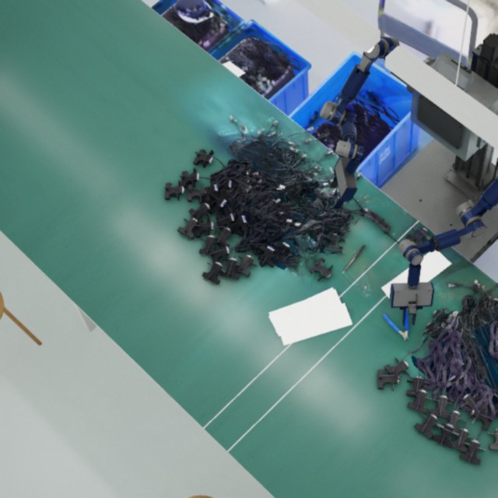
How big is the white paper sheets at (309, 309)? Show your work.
Physical span ~ 27.7 cm
Opposite edges: (273, 326), (338, 297)
Span in pixels = sqrt((338 - 273)**2 + (326 - 297)**2) = 71 px
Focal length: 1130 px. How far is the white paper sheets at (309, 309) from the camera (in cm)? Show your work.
Depth = focal length * physical span / span in pixels = 1130 * 27.7 / 71 = 440.9 cm
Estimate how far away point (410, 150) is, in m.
5.343
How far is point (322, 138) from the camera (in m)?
5.150
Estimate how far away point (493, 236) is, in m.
4.917
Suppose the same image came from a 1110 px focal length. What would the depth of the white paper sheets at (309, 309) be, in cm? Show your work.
Depth = focal length * physical span / span in pixels = 1110 * 27.7 / 71 = 433.1 cm
